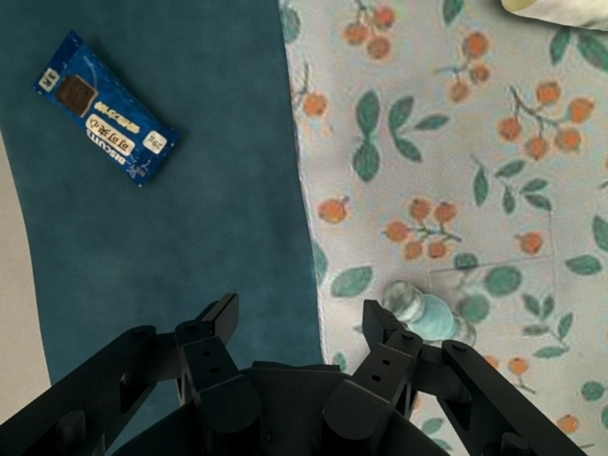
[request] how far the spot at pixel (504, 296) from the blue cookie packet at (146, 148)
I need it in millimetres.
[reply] Straight line: 357 mm.
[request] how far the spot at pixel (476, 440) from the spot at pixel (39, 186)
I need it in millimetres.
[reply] Straight line: 358 mm.
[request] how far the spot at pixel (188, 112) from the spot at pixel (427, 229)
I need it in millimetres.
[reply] Straight line: 247 mm.
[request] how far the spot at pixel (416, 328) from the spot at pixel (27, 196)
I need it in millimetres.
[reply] Straight line: 381 mm.
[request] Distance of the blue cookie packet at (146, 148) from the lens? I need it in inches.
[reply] About 7.9 in.
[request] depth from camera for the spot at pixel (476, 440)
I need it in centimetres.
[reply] It's roughly 7.3 cm from the lens.
